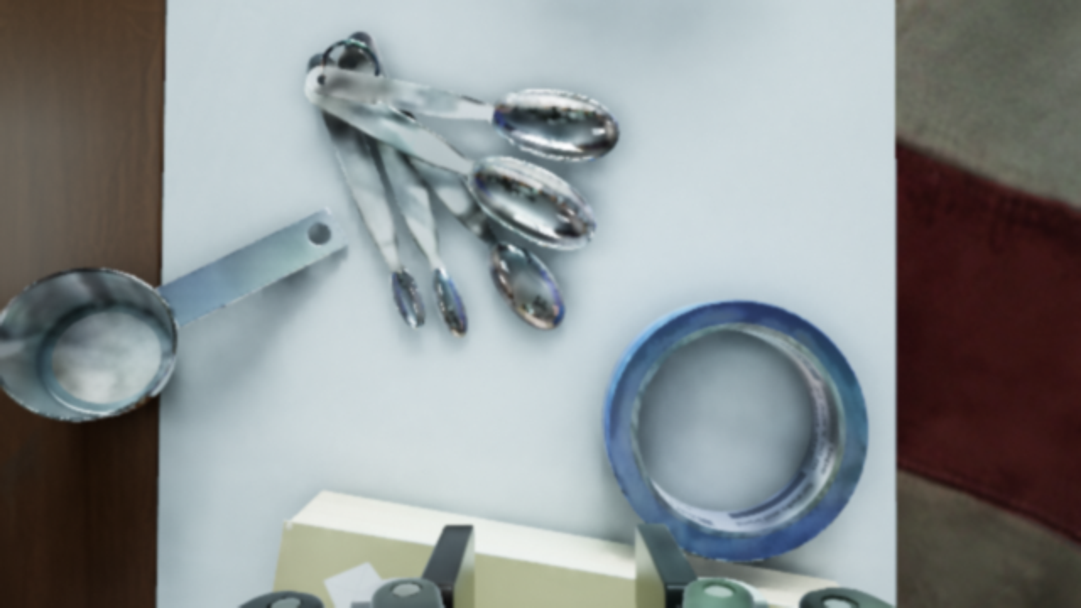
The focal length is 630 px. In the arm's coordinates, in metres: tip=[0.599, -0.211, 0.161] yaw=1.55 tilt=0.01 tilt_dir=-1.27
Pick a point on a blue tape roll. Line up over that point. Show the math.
Blue tape roll: pixel (821, 494)
Going straight down, the gripper lands at: (552, 468)
Offset right in the picture ≈ 0.097 m
Offset up in the picture ≈ -0.002 m
Picture right, in the arm's axes = (cos(yaw), sin(yaw)) = (cos(1.55), sin(1.55)) = (0.021, 1.000)
Picture up, in the arm's axes = (-sin(yaw), cos(yaw)) = (-1.000, 0.021)
Move = offset right * picture right + offset up * picture up = 0.097 * (0.021, 1.000) + (-0.002) * (-1.000, 0.021) = (0.004, 0.097) m
Target = tip + move = (0.599, -0.211) + (0.004, 0.097) = (0.603, -0.114) m
Distance to move = sqrt(0.004^2 + 0.097^2) = 0.097 m
Already lined up (within 0.02 m)? 0.097 >= 0.02, so no
